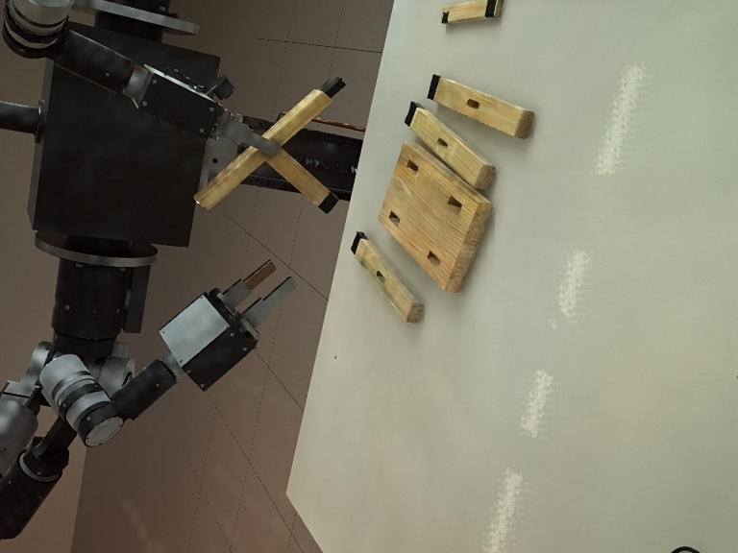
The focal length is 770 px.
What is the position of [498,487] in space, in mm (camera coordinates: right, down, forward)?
(159, 259, 940)

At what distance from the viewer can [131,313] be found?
1.361 meters

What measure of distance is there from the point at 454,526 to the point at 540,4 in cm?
68.0

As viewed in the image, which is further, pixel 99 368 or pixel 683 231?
pixel 99 368

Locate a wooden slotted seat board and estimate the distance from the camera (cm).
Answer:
(440, 232), 105.6 cm

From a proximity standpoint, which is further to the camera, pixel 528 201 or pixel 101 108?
pixel 101 108

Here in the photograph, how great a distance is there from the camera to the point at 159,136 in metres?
1.261

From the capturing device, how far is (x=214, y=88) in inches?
36.32

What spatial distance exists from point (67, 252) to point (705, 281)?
96.4cm

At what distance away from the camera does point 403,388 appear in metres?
1.153

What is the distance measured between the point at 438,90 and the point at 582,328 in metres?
0.440

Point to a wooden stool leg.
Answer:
[289,130]

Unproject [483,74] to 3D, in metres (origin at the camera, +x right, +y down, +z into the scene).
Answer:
(0.157, -0.276, 1.046)

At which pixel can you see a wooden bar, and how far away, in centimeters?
(277, 162), 98.2 centimeters

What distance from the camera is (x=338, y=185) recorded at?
1.738m

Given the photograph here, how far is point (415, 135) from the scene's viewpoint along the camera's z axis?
3.901ft

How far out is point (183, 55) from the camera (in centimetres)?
124.2

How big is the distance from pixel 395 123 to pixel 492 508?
2.054 ft

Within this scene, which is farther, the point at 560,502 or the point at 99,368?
the point at 99,368

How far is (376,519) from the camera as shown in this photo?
118.7cm
